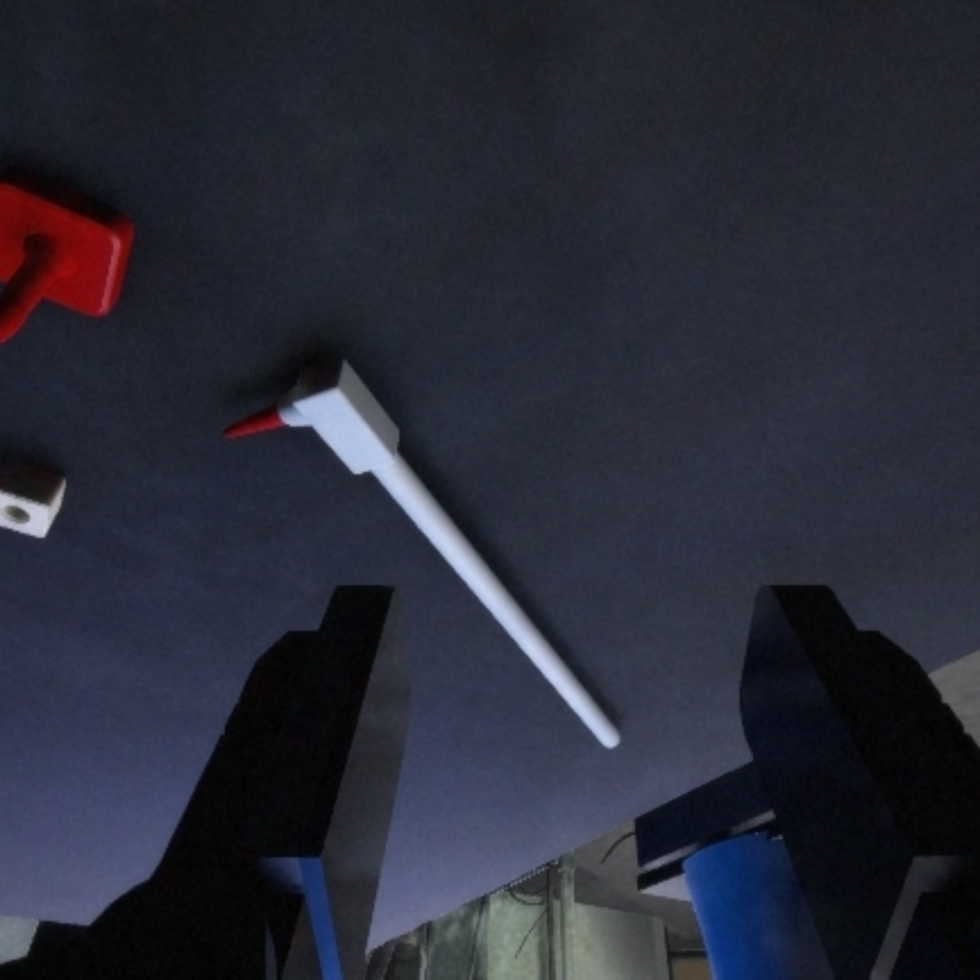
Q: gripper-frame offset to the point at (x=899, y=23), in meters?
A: Right 0.060 meters, up 0.069 meters and forward 0.089 meters
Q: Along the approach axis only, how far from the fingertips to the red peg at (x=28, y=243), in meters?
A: 0.095 meters
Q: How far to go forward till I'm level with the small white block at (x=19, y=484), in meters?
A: 0.121 meters
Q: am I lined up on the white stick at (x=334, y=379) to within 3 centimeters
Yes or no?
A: No
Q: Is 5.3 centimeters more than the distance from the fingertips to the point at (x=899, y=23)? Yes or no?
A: No
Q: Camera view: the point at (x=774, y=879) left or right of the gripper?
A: Right
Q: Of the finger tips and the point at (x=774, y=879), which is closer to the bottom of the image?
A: The point at (x=774, y=879)
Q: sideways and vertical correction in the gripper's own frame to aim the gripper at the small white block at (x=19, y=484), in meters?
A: Left 0.145 meters and down 0.038 meters
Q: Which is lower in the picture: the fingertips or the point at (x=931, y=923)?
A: The point at (x=931, y=923)
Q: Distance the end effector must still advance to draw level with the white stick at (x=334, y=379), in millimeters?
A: 106 millimeters
